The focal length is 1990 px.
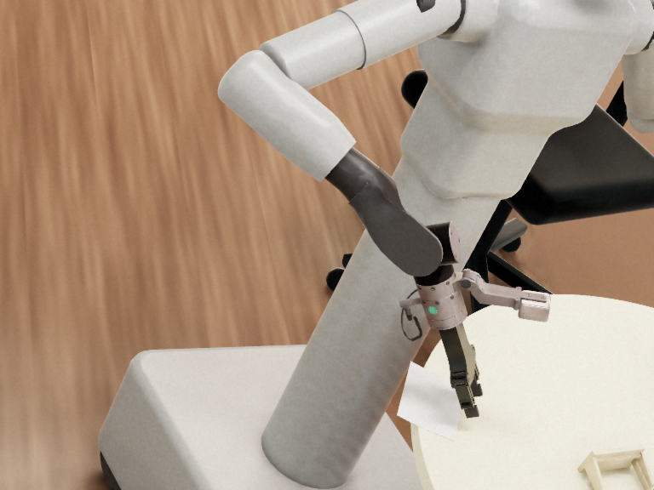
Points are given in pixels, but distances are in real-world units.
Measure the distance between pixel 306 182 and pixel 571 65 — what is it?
5.999 feet

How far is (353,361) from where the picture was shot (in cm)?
325.2

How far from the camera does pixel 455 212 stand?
10.119 ft

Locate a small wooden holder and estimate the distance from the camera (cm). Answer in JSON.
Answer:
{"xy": [632, 456], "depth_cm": 289.0}

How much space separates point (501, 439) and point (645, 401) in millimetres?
338

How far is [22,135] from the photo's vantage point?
14.447ft

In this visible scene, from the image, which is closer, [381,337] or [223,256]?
[381,337]

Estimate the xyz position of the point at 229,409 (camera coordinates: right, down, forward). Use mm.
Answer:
(-170, 288, 3482)

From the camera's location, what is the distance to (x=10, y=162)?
14.119 feet

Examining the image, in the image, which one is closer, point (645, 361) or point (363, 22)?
point (363, 22)

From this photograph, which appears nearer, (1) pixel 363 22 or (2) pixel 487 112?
(1) pixel 363 22

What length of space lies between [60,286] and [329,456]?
897 mm

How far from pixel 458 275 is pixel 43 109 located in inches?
78.13

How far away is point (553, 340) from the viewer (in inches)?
122.86

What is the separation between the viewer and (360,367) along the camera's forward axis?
3.256m

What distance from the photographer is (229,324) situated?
4.145 metres

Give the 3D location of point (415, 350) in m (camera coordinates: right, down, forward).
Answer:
(0.147, 0.175, 3.281)

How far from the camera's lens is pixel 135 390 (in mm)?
3469

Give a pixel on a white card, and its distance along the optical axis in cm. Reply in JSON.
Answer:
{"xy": [421, 409], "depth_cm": 283.5}
